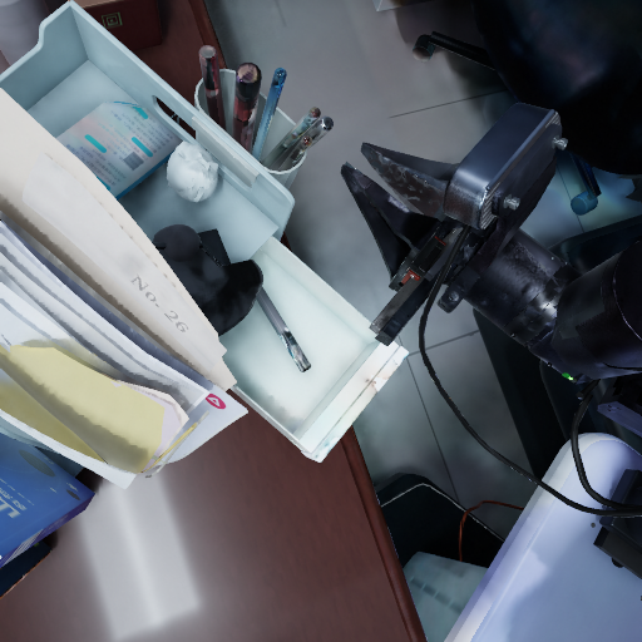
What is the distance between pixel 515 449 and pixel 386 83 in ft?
3.278

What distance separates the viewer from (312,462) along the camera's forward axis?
55.3 cm

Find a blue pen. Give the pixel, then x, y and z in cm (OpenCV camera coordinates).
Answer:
(273, 88), at (-3.1, -15.2, 37.5)

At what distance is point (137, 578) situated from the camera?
1.664ft

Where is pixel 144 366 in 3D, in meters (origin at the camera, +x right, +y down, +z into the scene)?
(-0.073, 0.019, 0.236)

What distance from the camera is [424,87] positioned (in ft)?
5.036

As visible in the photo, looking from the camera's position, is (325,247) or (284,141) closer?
(284,141)

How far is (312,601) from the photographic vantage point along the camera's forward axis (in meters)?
0.532

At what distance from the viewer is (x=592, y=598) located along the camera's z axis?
592mm

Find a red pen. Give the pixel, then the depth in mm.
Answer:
(212, 74), 378 mm

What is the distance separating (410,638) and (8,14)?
651 millimetres

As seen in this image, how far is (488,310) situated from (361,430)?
40.42 inches

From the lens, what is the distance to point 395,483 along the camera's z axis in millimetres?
1236

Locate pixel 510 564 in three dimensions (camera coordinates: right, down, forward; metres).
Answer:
(0.198, 0.255, 0.598)

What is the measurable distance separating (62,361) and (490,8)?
42.98 inches

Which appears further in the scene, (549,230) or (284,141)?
(549,230)

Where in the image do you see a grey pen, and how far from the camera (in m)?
(282, 326), 0.486 m

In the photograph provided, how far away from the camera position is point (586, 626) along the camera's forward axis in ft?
1.922

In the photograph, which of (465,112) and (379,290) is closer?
(379,290)

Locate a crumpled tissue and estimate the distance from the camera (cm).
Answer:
[186,161], 39.9 cm

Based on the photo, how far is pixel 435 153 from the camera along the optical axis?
4.947ft

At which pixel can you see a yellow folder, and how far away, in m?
(141, 418), 0.258 m
